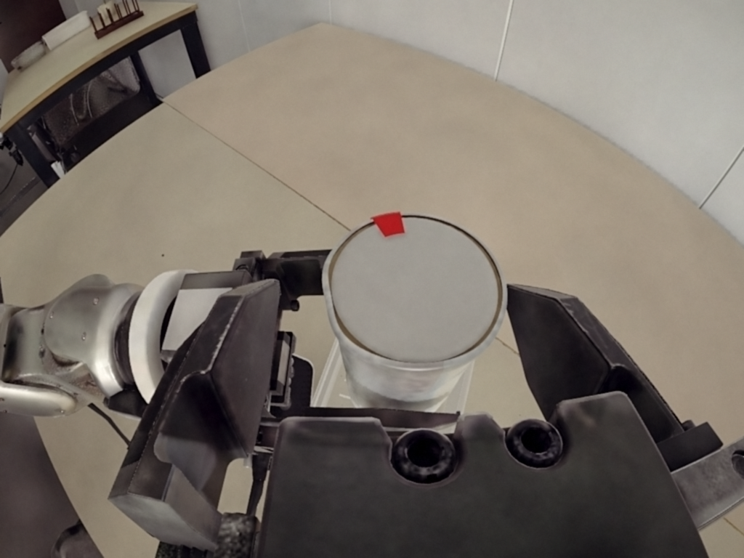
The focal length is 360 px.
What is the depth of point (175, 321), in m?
0.116
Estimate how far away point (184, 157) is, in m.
0.425
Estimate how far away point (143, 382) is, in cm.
11.3
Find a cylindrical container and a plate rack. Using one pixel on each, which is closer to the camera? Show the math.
Cylindrical container: pixel (394, 320), depth: about 9.2 cm
Plate rack: pixel (136, 15), depth: about 92.1 cm
Depths: 9.2 < 92.1
Closer: cylindrical container
